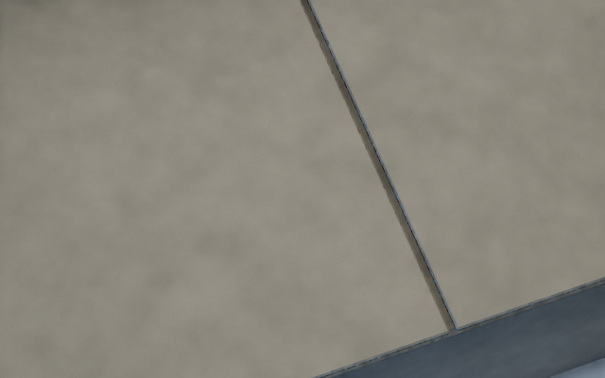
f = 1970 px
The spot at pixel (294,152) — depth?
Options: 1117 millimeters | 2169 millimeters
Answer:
1117 millimeters
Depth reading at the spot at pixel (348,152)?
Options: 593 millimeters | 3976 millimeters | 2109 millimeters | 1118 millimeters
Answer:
1118 millimeters
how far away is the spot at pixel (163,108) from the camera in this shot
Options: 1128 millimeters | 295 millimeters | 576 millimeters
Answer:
1128 millimeters
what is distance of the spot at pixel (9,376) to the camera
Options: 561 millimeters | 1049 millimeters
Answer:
1049 millimeters
